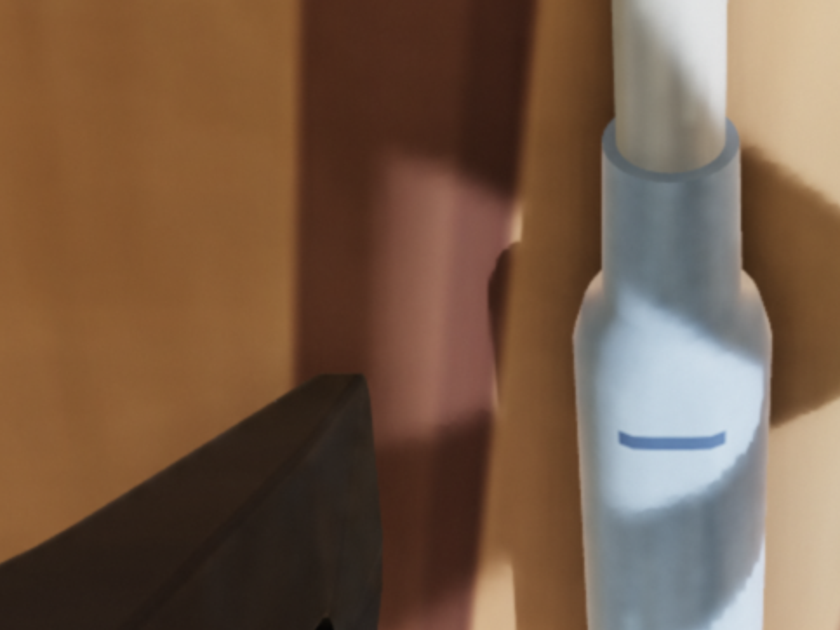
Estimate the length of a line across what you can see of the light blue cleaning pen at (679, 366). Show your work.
Real size ≈ 1.2 cm
Opposite edges: (574, 366), (770, 366)
Size in pixels = 770 − 574 = 196 px
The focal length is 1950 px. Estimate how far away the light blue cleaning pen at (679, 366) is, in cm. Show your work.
Depth = focal length × real size ÷ size in pixels = 1950 × 1.2 ÷ 196 = 11.9 cm
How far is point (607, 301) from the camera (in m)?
0.116
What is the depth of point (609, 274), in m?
0.114
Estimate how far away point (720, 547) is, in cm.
12.4
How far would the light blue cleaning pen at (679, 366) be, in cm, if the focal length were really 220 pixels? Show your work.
Depth = focal length × real size ÷ size in pixels = 220 × 1.2 ÷ 196 = 1.3 cm
